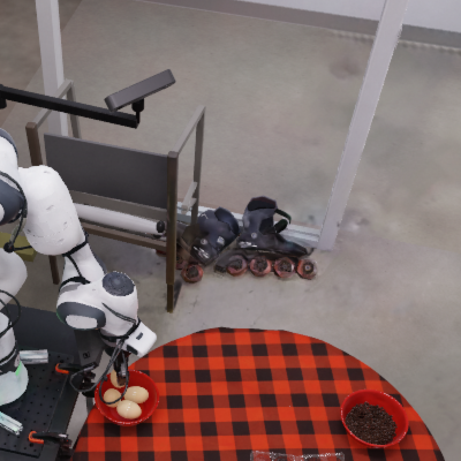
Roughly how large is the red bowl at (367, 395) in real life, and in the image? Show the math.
True span ≈ 15.7 cm
Opposite edges: (341, 418), (407, 418)
Span in the image = 407 - 341 = 66 px
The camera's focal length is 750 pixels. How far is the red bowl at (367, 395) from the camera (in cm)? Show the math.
Depth = focal length · true span / span in the image = 750 · 15.7 / 66 = 178.4 cm
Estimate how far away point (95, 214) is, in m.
2.757
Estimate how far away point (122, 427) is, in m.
1.881
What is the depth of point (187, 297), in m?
3.108
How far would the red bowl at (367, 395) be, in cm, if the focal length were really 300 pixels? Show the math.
Depth = focal length · true span / span in the image = 300 · 15.7 / 66 = 71.4 cm
